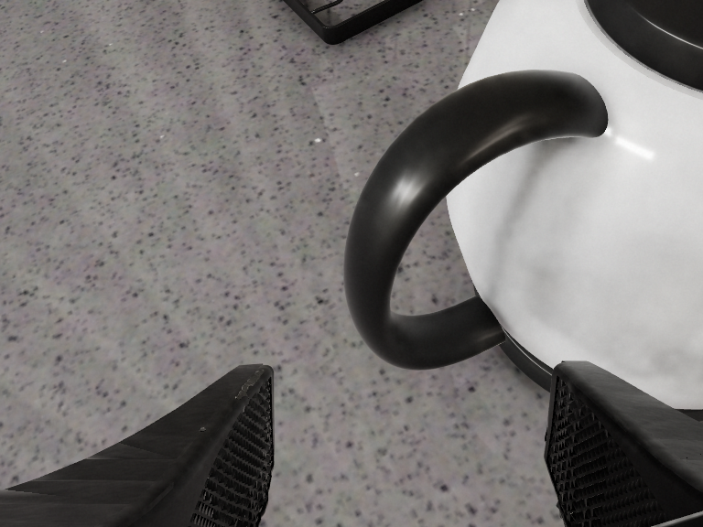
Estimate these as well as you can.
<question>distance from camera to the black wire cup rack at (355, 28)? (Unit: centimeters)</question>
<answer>Looks like 41.0 cm.</answer>
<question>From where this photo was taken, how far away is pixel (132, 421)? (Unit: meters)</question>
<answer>Somewhere near 0.293 m.</answer>
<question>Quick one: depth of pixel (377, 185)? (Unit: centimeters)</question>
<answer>15.5 cm, roughly.</answer>
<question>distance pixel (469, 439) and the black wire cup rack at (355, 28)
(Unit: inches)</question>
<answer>Close to 10.6 in.</answer>
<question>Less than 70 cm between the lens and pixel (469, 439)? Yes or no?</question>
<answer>yes</answer>
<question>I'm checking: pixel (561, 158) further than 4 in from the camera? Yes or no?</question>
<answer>yes</answer>
